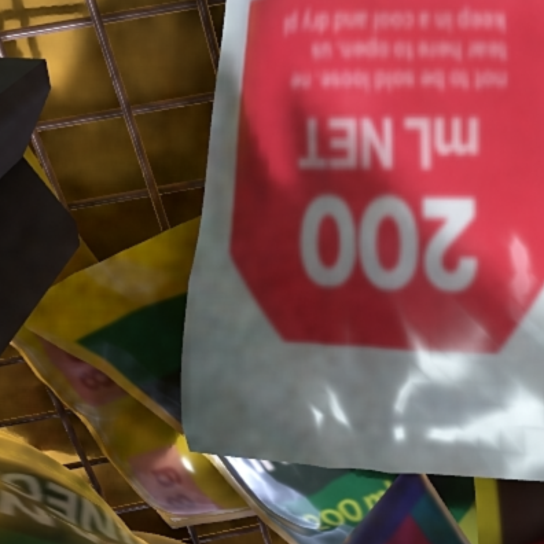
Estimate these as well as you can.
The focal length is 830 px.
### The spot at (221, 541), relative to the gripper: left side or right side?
left

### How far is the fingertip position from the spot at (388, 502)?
10.9 centimetres

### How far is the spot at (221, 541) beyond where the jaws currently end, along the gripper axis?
9.2 centimetres

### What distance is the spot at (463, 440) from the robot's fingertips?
7.4 centimetres

